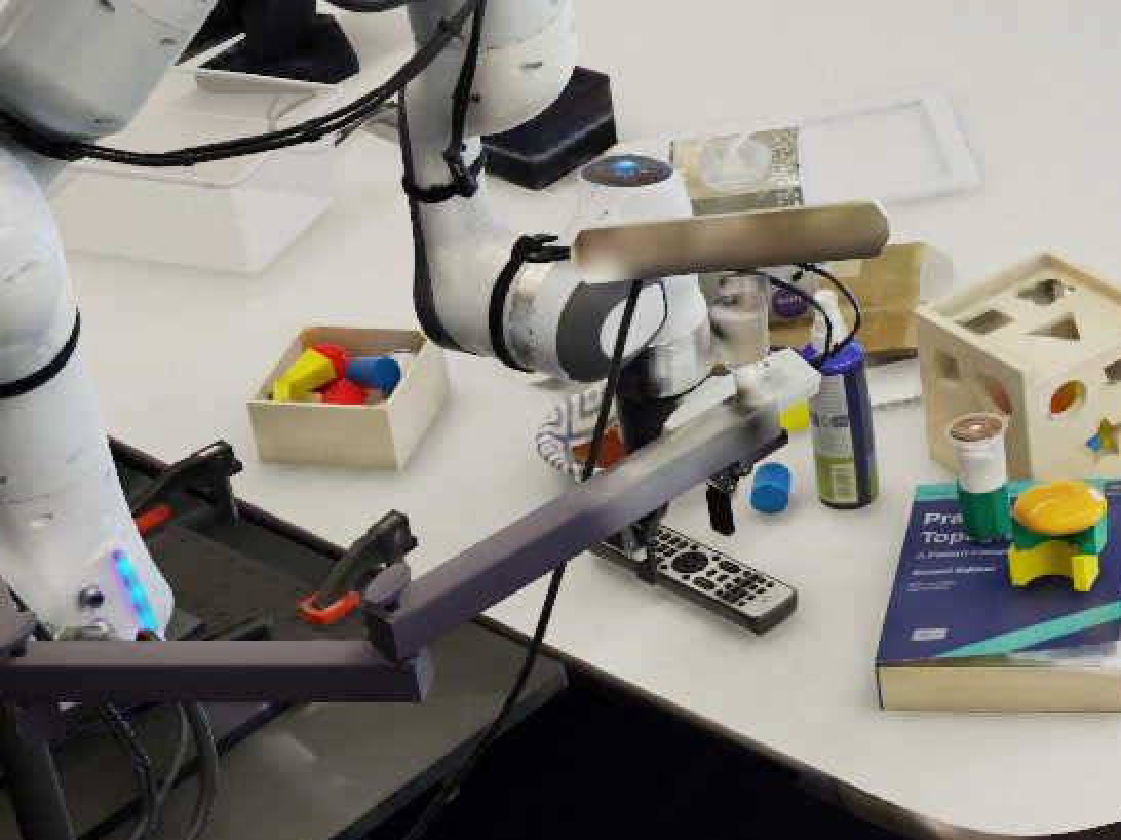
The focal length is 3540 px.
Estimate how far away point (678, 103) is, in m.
3.495
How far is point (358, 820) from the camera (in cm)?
236.7
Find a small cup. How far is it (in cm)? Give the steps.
Pixel: (976, 440)
Edge pixels: (976, 413), (976, 492)
Span in the image = 492 - 413 = 79 px
True span: about 6.1 cm
Distance from the camera = focal length * true span / span in the image = 3540 * 6.1 / 79 = 273.3 cm
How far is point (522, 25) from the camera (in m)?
2.370
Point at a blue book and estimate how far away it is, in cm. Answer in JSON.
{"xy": [1046, 633], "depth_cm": 258.2}
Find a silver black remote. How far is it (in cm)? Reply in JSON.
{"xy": [731, 602], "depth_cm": 273.4}
